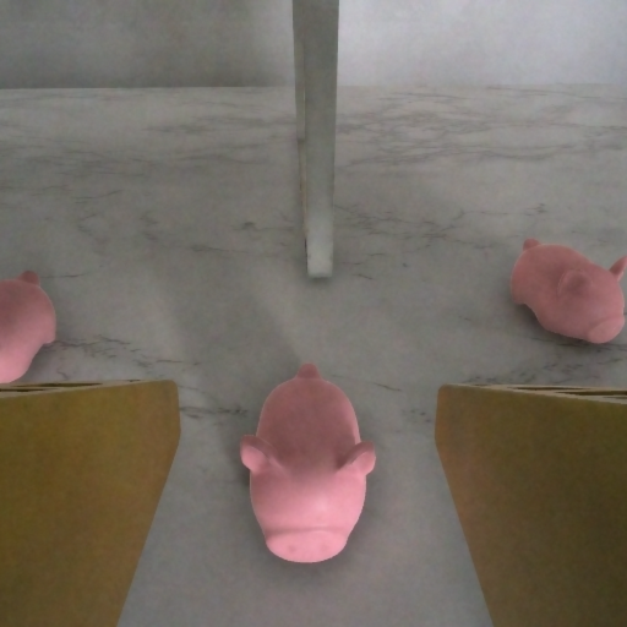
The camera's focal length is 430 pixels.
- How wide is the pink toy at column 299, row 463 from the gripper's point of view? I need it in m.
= 0.032
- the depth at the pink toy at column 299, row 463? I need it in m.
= 0.102
